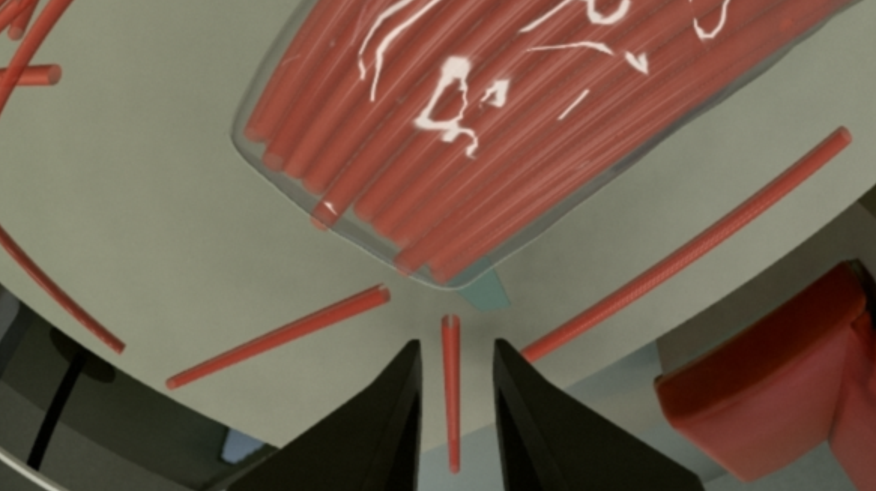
left shift needed to align gripper with point (598, 359)?
No

How far away along the pointing direction is point (433, 403) from the gripper fingertips (centimetres)?
1.7

What 3D move, in the hand's own frame, puts the fingertips on point (428, 403) (centimetres)?
left by 1.2, then down by 4.0, then forward by 1.7

